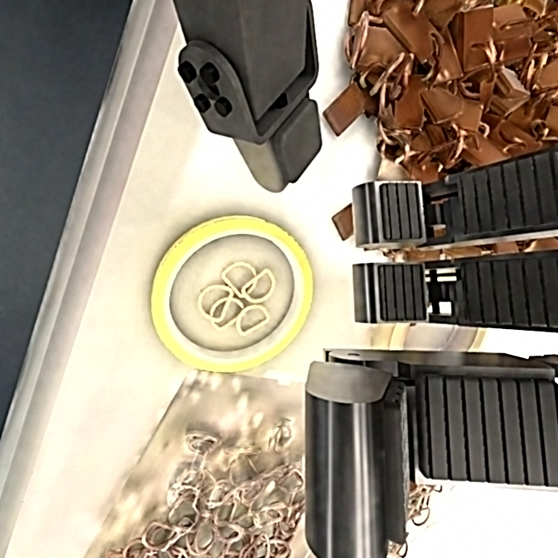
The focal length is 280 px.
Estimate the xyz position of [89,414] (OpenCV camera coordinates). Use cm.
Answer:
(-10.5, 7.3, 15.5)

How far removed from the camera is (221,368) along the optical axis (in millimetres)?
166

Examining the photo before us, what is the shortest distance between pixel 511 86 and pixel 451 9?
52mm

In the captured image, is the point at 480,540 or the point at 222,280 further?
the point at 480,540

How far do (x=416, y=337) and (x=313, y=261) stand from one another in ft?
0.402

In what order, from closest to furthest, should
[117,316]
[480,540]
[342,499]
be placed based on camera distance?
[342,499] → [117,316] → [480,540]

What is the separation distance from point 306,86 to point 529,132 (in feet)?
0.559

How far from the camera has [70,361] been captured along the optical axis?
142 mm

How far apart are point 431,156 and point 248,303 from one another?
137 mm

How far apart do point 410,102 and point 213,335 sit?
0.170m

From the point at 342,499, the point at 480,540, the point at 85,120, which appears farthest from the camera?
the point at 85,120

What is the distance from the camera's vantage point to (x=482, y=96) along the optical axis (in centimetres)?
15.5

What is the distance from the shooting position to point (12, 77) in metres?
0.581

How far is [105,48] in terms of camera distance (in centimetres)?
62.7

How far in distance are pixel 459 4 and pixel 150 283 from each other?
0.699ft

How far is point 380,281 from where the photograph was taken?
0.347 feet

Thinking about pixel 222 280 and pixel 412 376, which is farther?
pixel 222 280

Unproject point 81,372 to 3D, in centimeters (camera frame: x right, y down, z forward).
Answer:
(-10.4, 4.8, 14.6)

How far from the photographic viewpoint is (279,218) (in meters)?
0.160

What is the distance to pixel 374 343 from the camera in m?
0.219

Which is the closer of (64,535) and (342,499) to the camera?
(342,499)

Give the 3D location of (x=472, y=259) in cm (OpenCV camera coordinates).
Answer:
(6.7, -0.8, 10.3)

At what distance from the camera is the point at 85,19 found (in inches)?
23.44
